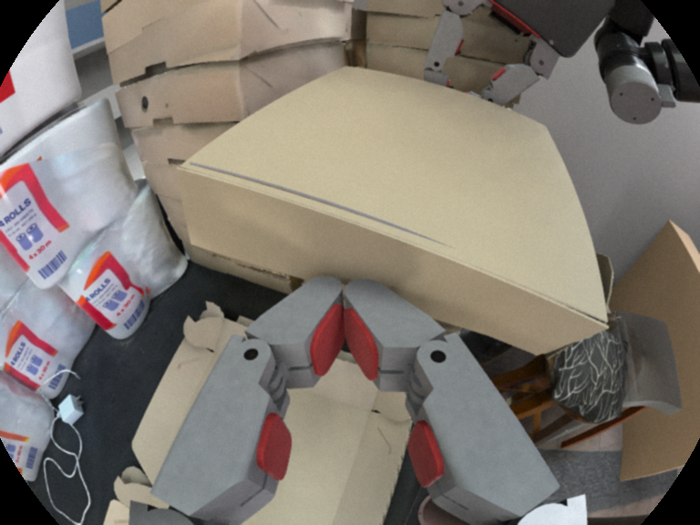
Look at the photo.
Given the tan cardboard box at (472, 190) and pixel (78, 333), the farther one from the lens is pixel (78, 333).
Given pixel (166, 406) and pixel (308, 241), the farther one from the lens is pixel (166, 406).
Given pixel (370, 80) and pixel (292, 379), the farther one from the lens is pixel (370, 80).
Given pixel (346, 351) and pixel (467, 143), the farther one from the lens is pixel (346, 351).
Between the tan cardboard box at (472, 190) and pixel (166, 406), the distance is 43.1 cm.
